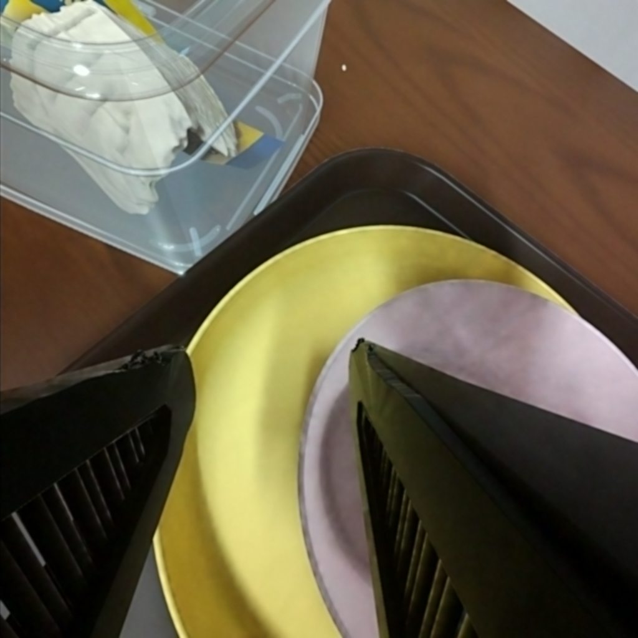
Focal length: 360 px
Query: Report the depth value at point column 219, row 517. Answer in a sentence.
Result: Point column 219, row 517 sits about 12.7 centimeters away.
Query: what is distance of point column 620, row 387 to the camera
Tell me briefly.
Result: Estimated at 12.1 centimeters.
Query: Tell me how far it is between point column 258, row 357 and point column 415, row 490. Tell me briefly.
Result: Somewhere around 12.2 centimeters.
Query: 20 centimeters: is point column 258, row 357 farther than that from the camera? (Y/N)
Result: N
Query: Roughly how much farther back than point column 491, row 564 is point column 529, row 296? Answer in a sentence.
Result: The gap is 10.2 centimeters.
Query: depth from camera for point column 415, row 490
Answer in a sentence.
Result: It's roughly 3.1 centimeters from the lens.
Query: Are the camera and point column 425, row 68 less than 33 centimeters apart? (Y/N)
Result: Y
